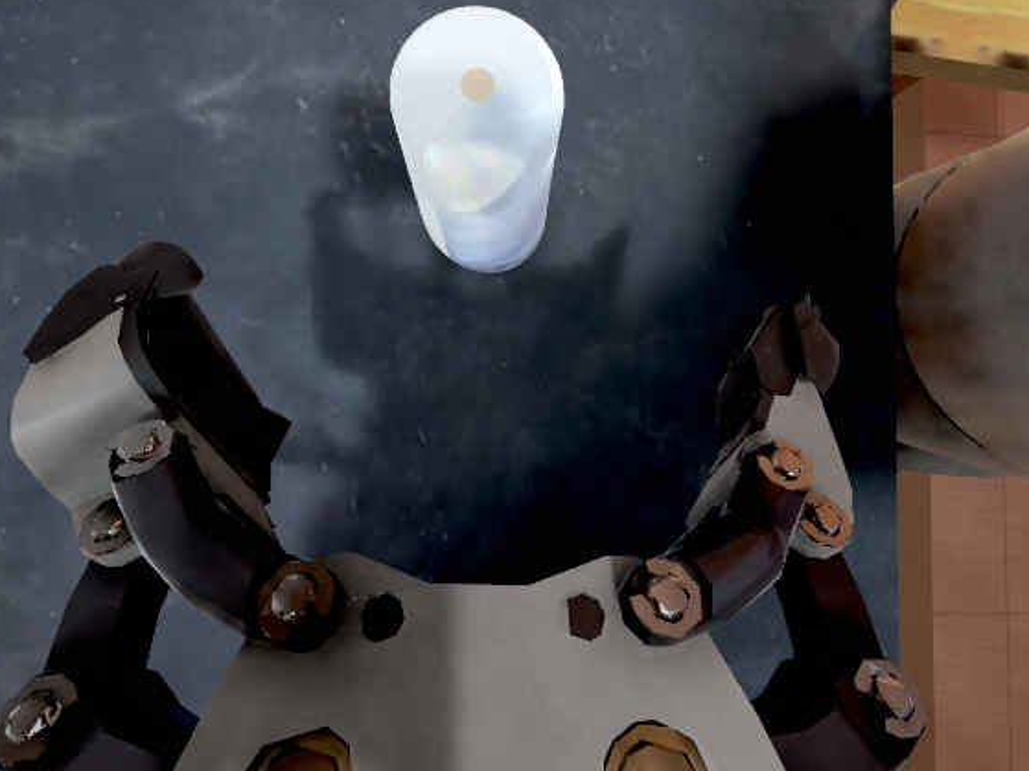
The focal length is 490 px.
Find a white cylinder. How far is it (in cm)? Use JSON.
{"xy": [466, 67], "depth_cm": 16.3}
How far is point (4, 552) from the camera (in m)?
0.218
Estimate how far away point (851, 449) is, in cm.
24.8
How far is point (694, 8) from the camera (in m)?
0.254
